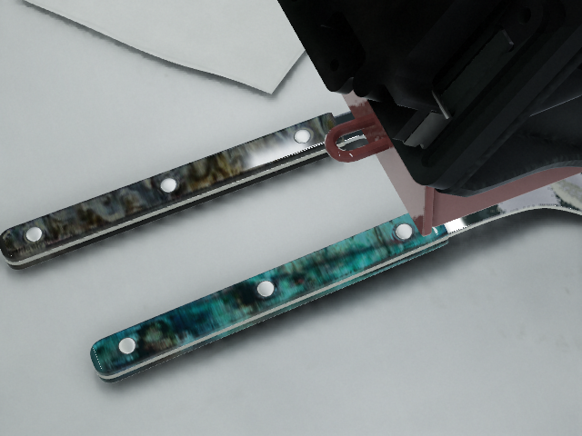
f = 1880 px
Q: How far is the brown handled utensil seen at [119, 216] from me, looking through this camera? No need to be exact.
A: Estimated at 60 centimetres.
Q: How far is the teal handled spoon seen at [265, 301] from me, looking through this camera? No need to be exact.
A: Estimated at 58 centimetres.
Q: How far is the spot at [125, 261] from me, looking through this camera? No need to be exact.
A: Estimated at 60 centimetres.
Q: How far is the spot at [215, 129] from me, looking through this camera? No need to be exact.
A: Estimated at 63 centimetres.
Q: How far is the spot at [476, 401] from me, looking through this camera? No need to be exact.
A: Estimated at 56 centimetres.
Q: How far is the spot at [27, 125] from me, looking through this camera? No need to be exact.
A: Estimated at 64 centimetres.
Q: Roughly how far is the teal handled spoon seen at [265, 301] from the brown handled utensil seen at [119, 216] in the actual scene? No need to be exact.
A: ~6 centimetres
